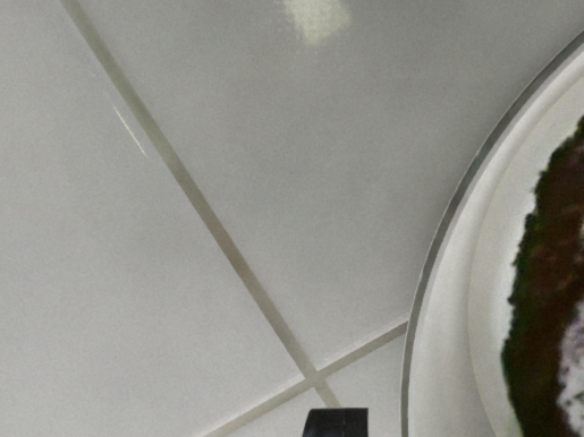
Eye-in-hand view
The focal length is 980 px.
Prompt: Determine whether pixel (x=276, y=14) is positioned at a distance of less than 38 cm from the camera. True or false?
Response: true

Prompt: How far off is pixel (x=343, y=328) from whoever took this picture? Report lengths in centimetres.
Response: 21.1 cm

Prompt: Taking depth into account, what's the distance between pixel (x=276, y=14) and pixel (x=128, y=36)? Report lengths in centimetres.
Response: 3.0 cm

Prompt: What's the depth of pixel (x=22, y=223) in this frame? Report lengths in centimetres.
Response: 21.0 cm

